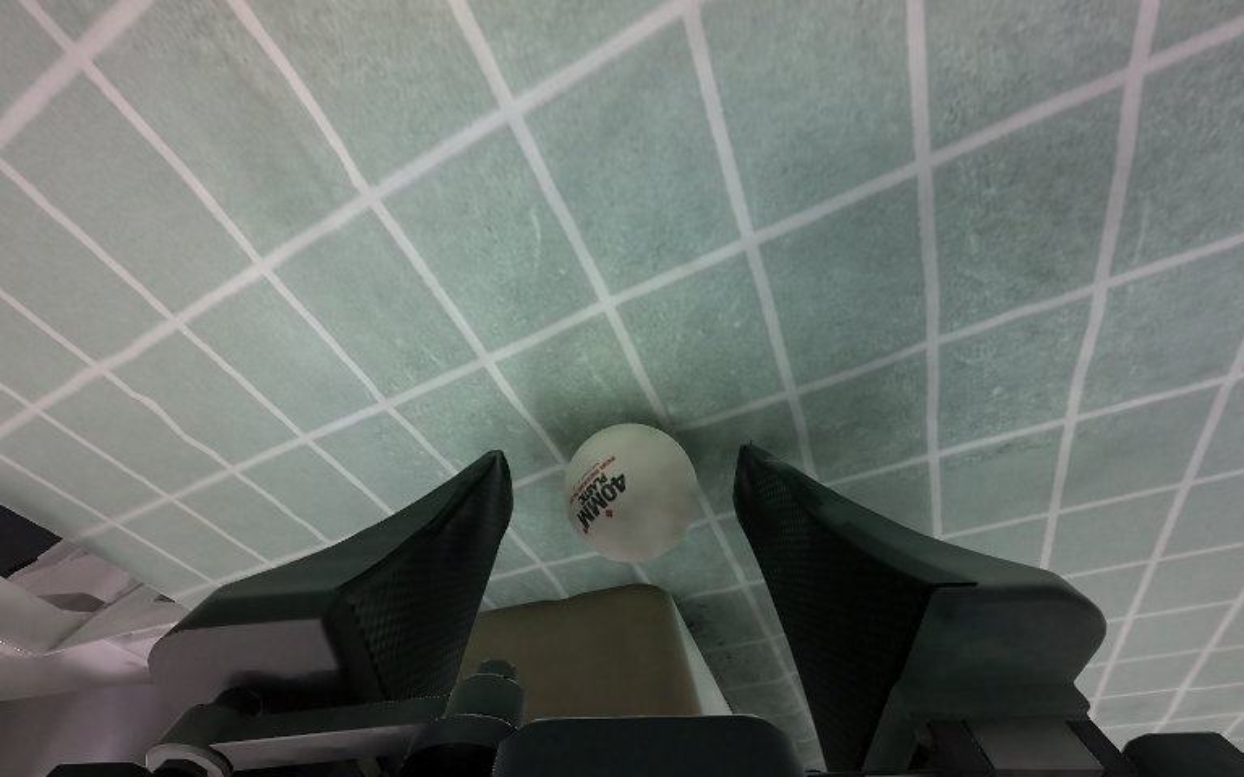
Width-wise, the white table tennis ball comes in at 1.5 inches.
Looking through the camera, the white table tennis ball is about 3.8 inches away.
